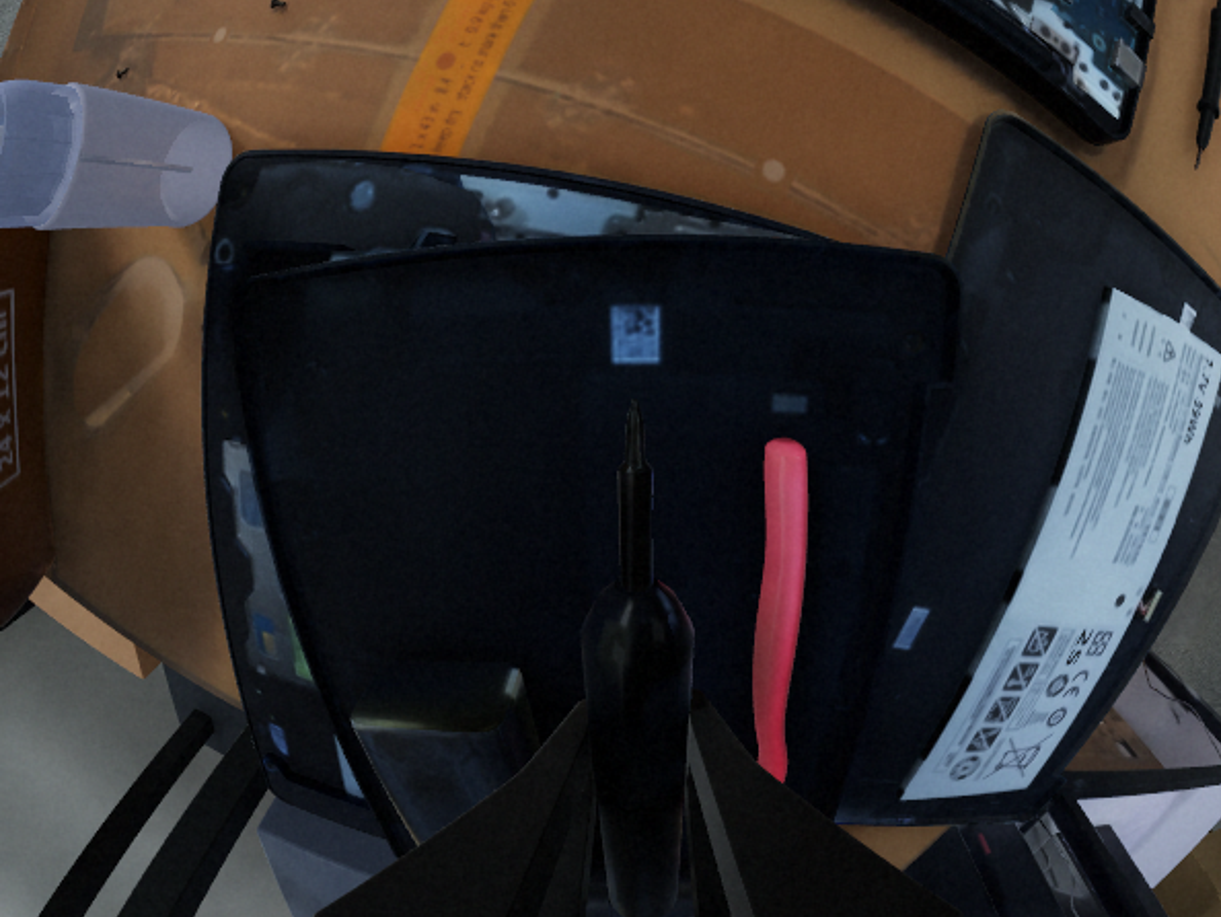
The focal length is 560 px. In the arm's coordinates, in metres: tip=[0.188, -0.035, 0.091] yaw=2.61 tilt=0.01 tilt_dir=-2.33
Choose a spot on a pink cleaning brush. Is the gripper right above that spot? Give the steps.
Pink cleaning brush: pixel (780, 570)
Going straight down, the gripper lands at: (643, 589)
Error right in the image ≈ 0.035 m
Error up in the image ≈ 0.014 m
Image right, in the arm's axes = (cos(yaw), sin(yaw)) = (cos(2.61), sin(2.61)) = (-0.862, 0.507)
Image up, in the arm's axes = (-sin(yaw), cos(yaw)) = (-0.507, -0.862)
Move = error right × image right + error up × image up = 0.035 × (-0.862, 0.507) + 0.014 × (-0.507, -0.862) = (-0.037, 0.006) m
Goal = tip + move = (0.188, -0.035) + (-0.037, 0.006) = (0.151, -0.029) m
Distance to move = √((-0.037)² + 0.006²) = 0.037 m
Lined up (within 0.02 m)? 0.037 ≥ 0.02, so no
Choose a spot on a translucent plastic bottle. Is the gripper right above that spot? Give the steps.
Translucent plastic bottle: pixel (183, 151)
Going straight down, the gripper lands at: (643, 589)
Error right in the image ≈ -0.136 m
Error up in the image ≈ 0.138 m
Image right, in the arm's axes = (cos(yaw), sin(yaw)) = (cos(2.61), sin(2.61)) = (-0.862, 0.507)
Image up, in the arm's axes = (-sin(yaw), cos(yaw)) = (-0.507, -0.862)
Move = error right × image right + error up × image up = -0.136 × (-0.862, 0.507) + 0.138 × (-0.507, -0.862) = (0.047, -0.188) m
Goal = tip + move = (0.188, -0.035) + (0.047, -0.188) = (0.235, -0.223) m
Distance to move = √(0.047² + (-0.188)²) = 0.194 m
Lined up (within 0.02 m)? 0.194 ≥ 0.02, so no
